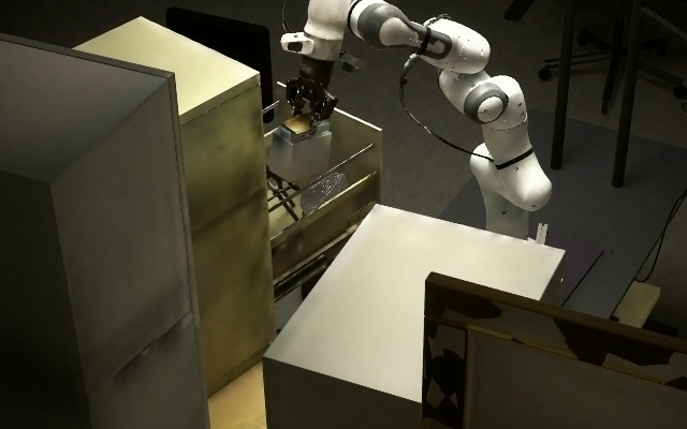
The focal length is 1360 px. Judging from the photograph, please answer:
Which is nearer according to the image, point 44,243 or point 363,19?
point 44,243

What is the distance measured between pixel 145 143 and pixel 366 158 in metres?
1.479

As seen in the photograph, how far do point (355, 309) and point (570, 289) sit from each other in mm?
1473

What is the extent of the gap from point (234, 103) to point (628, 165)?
69.63 inches

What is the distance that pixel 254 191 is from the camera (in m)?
2.978

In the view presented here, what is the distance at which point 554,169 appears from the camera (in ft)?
13.715

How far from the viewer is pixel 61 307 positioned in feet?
6.078

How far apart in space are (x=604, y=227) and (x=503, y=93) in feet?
2.869

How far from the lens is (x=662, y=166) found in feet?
13.732

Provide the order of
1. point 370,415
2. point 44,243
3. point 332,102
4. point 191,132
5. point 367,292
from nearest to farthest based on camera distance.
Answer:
point 44,243
point 370,415
point 367,292
point 191,132
point 332,102

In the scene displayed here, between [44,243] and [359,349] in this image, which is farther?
[359,349]

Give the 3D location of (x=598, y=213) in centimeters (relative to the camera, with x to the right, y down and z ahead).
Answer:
(74.7, -0.2, 399.4)

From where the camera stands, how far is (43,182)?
1.729 metres

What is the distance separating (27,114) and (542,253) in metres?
1.017

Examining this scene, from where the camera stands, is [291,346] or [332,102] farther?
[332,102]

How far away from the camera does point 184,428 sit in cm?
226.1

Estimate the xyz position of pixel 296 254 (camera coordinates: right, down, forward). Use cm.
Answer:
(-11.1, 9.6, 324.3)

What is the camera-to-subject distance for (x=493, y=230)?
3551 millimetres

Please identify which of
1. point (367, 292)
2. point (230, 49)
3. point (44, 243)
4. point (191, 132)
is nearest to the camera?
point (44, 243)

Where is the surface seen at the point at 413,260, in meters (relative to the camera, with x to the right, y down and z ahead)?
(0.127, 0.082, 2.458)

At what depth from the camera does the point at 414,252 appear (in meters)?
2.476

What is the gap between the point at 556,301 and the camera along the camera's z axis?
8.194 feet
